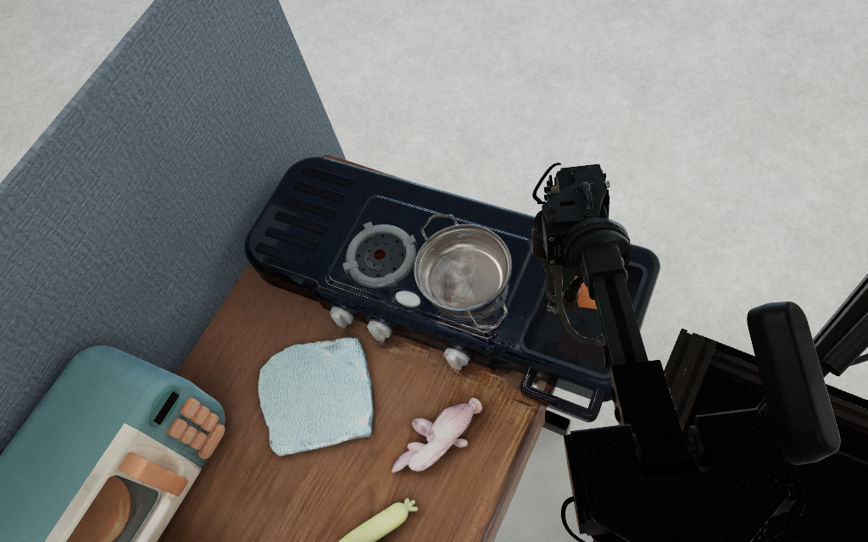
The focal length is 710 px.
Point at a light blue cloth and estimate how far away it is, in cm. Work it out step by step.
Location: (331, 391)
Opposite edges: (260, 406), (371, 383)
Apparent size = √((371 - 260)² + (406 - 383)²) = 113 px
True size ≈ 12.6 cm
Distance = focal length · true size / apparent size = 710 · 12.6 / 113 = 79.2 cm
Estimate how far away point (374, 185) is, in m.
0.852
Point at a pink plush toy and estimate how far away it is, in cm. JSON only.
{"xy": [426, 454], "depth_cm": 71.3}
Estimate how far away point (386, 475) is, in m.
0.728
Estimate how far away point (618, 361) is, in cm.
41.6
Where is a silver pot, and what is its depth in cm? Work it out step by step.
Location: (465, 267)
Opposite edges: (417, 253), (505, 287)
Apparent size = √((505 - 417)² + (287 - 253)²) = 94 px
True size ≈ 10.0 cm
Distance = focal length · true size / apparent size = 710 · 10.0 / 94 = 75.5 cm
